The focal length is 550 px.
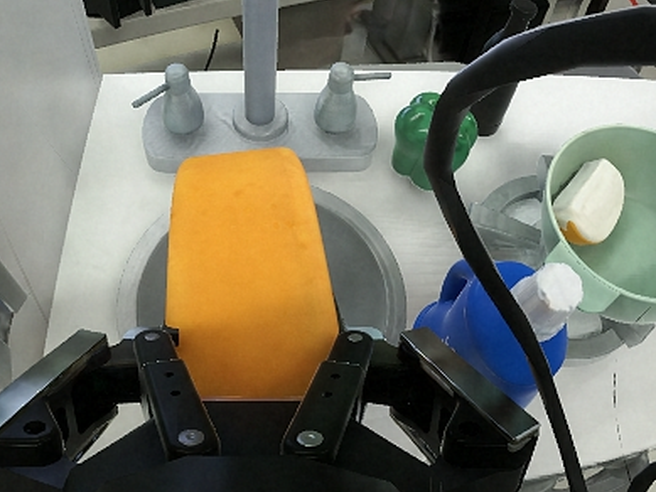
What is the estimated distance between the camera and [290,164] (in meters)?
0.201

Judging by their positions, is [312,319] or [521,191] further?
[521,191]

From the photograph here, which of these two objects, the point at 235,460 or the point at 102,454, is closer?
the point at 235,460

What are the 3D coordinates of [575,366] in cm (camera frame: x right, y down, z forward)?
(14.7, 7.5, 30.4)

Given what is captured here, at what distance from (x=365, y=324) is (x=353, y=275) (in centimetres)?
3.3

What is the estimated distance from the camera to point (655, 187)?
1.024 feet

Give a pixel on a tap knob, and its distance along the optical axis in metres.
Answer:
(339, 101), 0.328 metres

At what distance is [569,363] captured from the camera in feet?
0.983

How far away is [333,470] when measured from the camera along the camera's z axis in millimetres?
84

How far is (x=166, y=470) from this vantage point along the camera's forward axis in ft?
0.262

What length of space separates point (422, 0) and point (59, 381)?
1401mm

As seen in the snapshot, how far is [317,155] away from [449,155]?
0.260 meters

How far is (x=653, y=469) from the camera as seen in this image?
0.415ft

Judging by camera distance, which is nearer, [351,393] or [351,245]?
[351,393]

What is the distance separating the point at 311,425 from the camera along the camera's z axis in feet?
0.401

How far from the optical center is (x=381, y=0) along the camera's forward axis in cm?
148.8

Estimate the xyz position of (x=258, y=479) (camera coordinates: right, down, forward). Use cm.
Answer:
(-0.9, 3.5, 7.8)

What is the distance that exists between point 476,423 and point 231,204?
0.356ft
